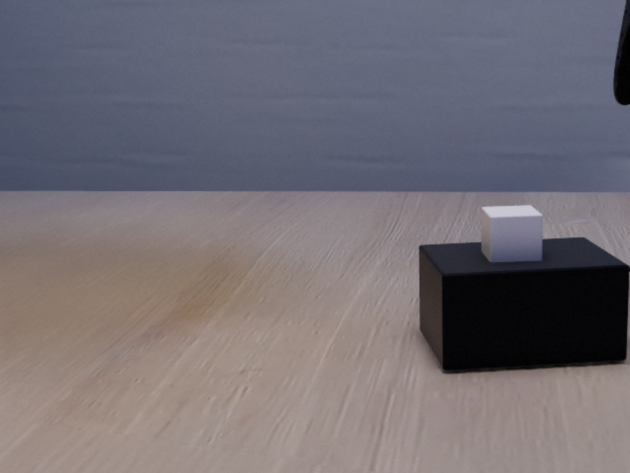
The 3D distance between the surface at 385,256 and the black box at pixel 477,307 comes to 191 mm.
Of the surface at 147,317 and the white block at pixel 509,236, the one sitting further away is the surface at 147,317.
As for the surface at 513,458 and the surface at 203,364, the farther away is the surface at 203,364.
From the viewpoint of this photo, the black box at pixel 477,307 is 376 mm away.
Looking through the camera, the surface at 385,256 is about 565 mm away.
From where the picture was taken, the surface at 27,444 is about 329 mm away.
The estimated distance from the white block at pixel 509,236 to the surface at 21,457 is 190 mm.
